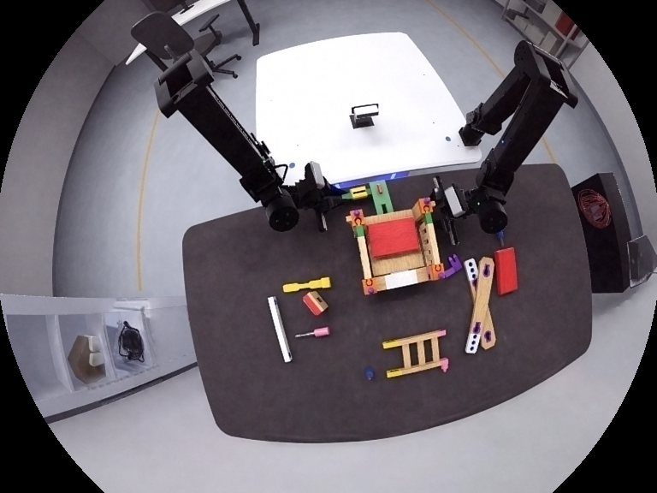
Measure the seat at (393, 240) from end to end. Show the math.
Real size ≈ 13.7 cm
Opposite edges: (388, 213), (399, 272)
Size in pixels = √((399 − 388)² + (272 − 213)²) = 60 px
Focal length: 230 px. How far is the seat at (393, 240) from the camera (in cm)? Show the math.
Depth = focal length × real size / size in pixels = 230 × 13.7 / 60 = 52.5 cm
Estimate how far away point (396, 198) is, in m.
0.571
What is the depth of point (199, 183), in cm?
155.9
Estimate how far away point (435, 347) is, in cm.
49.1
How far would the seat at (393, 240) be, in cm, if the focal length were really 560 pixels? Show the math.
Depth = focal length × real size / size in pixels = 560 × 13.7 / 60 = 127.9 cm
